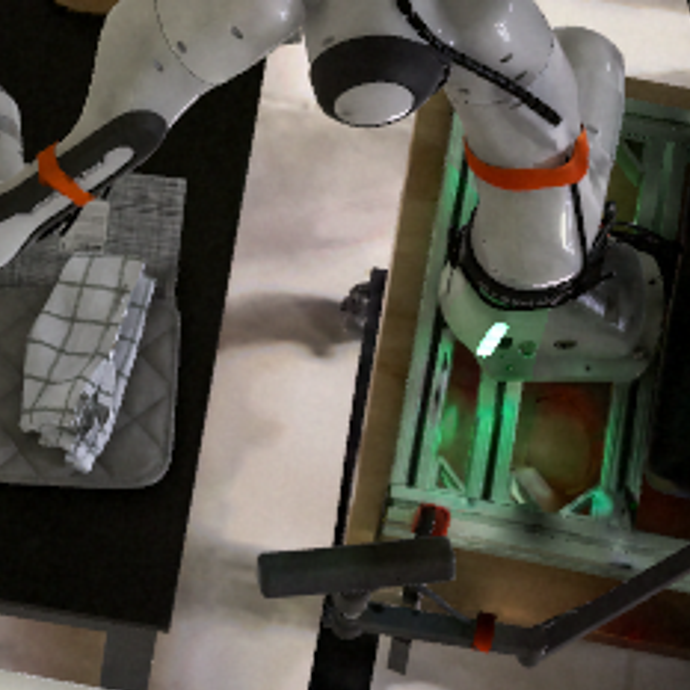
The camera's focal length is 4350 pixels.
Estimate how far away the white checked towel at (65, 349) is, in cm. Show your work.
True size ≈ 10.8 cm
Edge pixels: (26, 337), (129, 370)
Size in the image = √((129 − 26)² + (370 − 337)²) = 108 px
Depth = focal length × true size / size in the image = 4350 × 10.8 / 108 = 435.0 cm
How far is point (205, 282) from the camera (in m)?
4.403
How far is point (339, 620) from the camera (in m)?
3.810
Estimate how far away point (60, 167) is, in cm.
383.7
